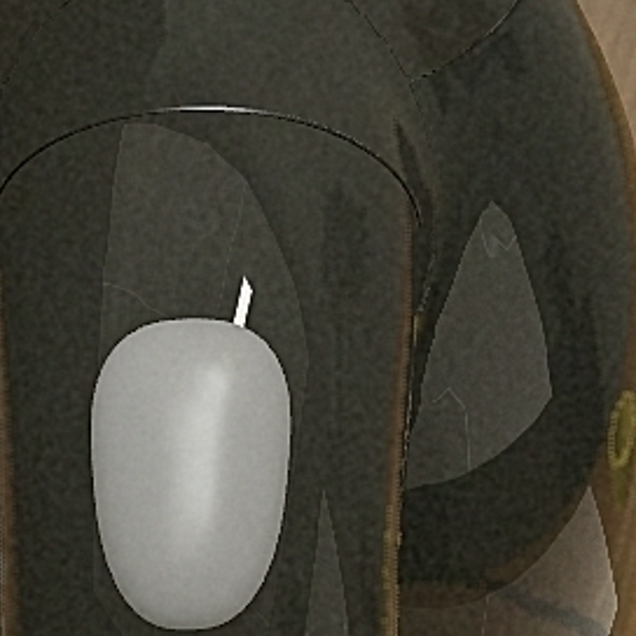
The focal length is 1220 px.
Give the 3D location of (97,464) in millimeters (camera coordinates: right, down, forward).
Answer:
(-18, 12, 102)

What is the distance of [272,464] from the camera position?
0.332 ft

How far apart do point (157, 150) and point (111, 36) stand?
20mm

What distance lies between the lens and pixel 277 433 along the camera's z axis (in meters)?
0.102

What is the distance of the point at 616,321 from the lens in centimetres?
16.7

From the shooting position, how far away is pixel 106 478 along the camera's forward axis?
10.1 centimetres

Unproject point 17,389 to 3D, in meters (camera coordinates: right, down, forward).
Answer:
(-0.027, 0.006, 0.111)

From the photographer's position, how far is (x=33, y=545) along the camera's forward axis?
4.11 inches

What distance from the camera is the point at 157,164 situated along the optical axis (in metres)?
0.114

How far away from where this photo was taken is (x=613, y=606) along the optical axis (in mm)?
194

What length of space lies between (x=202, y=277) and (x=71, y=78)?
3.1cm

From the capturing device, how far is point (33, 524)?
0.105m
